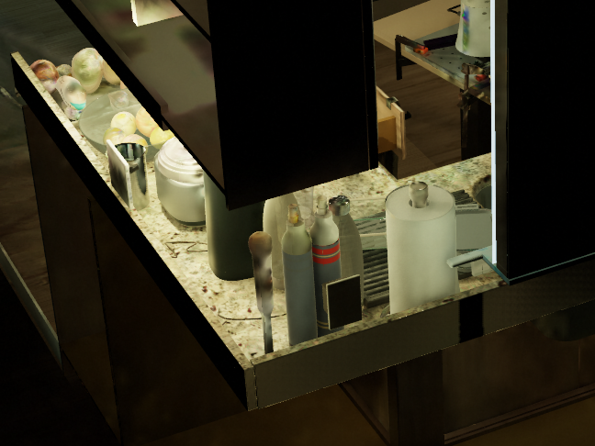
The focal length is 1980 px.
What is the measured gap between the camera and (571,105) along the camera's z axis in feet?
12.42

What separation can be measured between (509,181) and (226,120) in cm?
58.6

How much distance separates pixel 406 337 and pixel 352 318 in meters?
0.15

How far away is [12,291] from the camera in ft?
19.65

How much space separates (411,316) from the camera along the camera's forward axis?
401.8cm

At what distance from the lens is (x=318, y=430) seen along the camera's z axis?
5161 mm

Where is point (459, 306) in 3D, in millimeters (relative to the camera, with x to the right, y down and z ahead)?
(333, 173, 4061)

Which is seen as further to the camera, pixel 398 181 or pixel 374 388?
pixel 374 388

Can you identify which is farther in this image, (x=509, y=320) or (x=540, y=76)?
(x=509, y=320)

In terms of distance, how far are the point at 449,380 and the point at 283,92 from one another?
5.165 feet

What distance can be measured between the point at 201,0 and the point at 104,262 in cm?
132.1

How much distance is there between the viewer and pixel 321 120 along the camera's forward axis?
3.70 m

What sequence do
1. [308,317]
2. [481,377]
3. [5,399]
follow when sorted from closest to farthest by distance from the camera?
[308,317] < [481,377] < [5,399]

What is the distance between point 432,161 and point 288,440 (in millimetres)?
1621

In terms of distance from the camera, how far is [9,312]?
5.90 metres

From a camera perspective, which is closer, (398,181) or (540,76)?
(540,76)

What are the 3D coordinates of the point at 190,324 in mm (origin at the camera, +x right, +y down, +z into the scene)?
(-226, 215, 4182)

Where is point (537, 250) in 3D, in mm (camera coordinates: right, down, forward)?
(478, 54, 3929)

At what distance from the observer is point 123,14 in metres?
4.34

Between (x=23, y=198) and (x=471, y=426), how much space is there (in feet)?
6.50

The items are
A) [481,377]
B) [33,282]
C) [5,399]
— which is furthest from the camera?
[33,282]

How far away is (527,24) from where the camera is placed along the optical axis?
364.6cm

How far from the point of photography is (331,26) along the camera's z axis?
3603 mm
